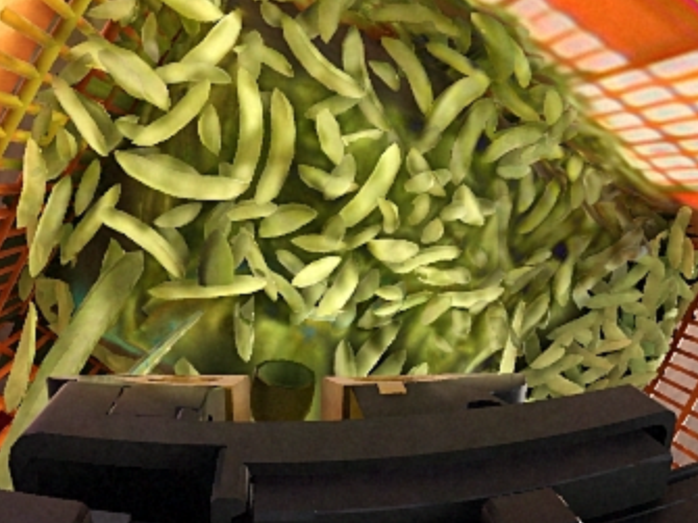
Query: quick q: the pods located at (365, 246) farther from cam than the spot at pixel (269, 207)?
Result: yes
Query: quick q: the spot at pixel (317, 92) farther from cam than the spot at pixel (319, 349)?
Result: no
Query: quick q: the spot at pixel (123, 105) farther from cam than the spot at pixel (109, 209)?
Result: yes
Query: quick q: the spot at pixel (390, 48) farther from cam than the spot at pixel (411, 313)?
Result: no
Query: what is distance between the pods located at (365, 246) and the spot at pixel (411, 313)
[millimetres]
Result: 68 millimetres
Query: Can you estimate how far the spot at pixel (317, 92) is from the spot at pixel (109, 209) in millimetres?
Result: 106 millimetres
